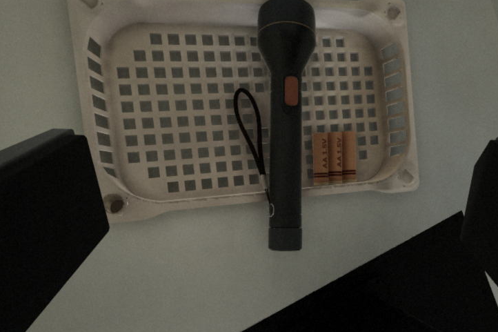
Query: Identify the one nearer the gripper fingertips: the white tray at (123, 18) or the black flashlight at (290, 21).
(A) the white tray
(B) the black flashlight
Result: B
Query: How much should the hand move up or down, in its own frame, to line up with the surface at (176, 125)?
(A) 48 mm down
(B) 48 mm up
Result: A
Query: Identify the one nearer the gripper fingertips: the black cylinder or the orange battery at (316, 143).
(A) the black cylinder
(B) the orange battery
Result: A
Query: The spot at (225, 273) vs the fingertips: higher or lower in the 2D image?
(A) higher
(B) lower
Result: B
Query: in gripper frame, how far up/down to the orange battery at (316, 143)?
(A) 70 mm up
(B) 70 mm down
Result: B
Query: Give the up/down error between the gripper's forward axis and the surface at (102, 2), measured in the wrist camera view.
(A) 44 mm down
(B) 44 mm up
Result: B
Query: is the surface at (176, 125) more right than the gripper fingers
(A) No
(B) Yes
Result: A
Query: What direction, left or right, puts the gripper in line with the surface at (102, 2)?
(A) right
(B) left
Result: B
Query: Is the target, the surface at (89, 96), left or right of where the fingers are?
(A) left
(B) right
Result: A
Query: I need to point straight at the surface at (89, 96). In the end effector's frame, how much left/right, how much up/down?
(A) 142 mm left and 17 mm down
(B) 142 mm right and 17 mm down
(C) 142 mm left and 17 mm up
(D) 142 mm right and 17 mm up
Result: A
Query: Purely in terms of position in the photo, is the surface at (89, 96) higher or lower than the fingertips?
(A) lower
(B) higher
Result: B
